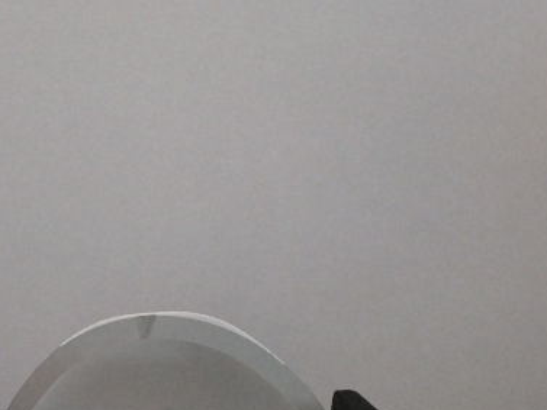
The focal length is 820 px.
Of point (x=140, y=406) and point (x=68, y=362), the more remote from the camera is point (x=140, y=406).
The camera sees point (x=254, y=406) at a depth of 11.4 cm.
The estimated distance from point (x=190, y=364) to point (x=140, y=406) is 1.1 cm.
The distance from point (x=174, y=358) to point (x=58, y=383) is 1.7 cm.
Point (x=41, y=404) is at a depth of 10.3 cm.
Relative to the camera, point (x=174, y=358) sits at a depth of 11.2 cm.
